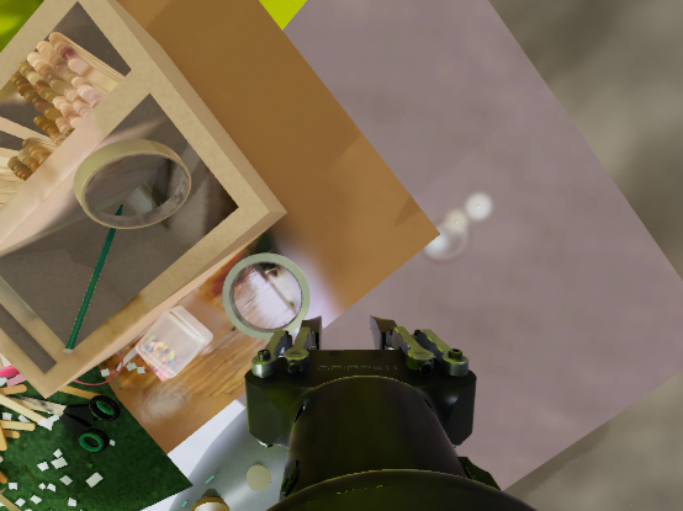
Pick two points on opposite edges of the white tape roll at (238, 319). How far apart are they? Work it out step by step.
Physical span ≈ 9.6 cm
Edges: (236, 326), (297, 266)
Span in the image = sqrt((297 - 236)^2 + (326 - 266)^2) = 86 px
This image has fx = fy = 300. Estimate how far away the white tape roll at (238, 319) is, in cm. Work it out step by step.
Depth = focal length * physical span / span in the image = 300 * 9.6 / 86 = 33.5 cm
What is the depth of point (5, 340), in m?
0.243
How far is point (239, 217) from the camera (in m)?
0.223
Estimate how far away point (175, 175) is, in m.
0.301
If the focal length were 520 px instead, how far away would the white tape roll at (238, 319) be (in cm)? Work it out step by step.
Depth = focal length * physical span / span in the image = 520 * 9.6 / 86 = 58.0 cm
